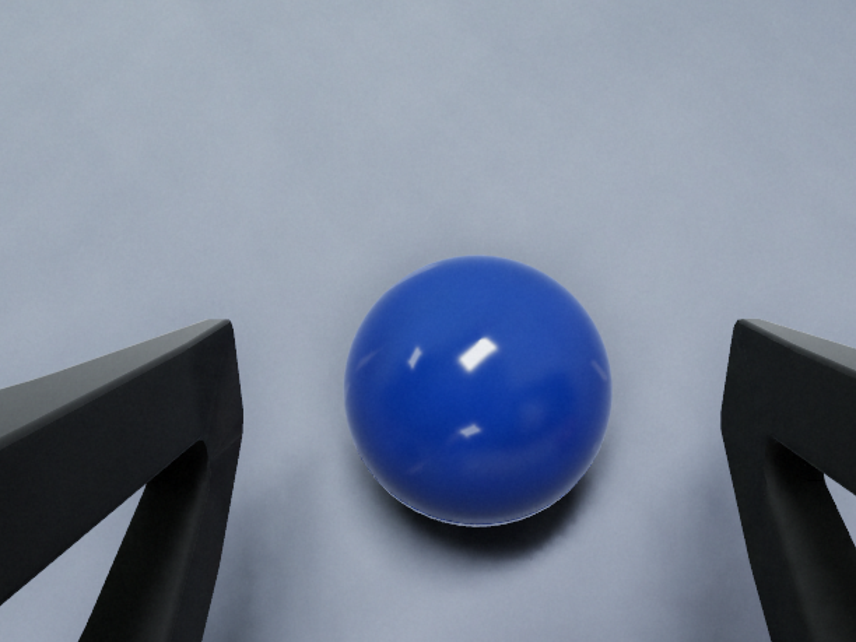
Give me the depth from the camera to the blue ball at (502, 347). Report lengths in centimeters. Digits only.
10.7
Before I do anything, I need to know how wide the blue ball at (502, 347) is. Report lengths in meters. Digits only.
0.032
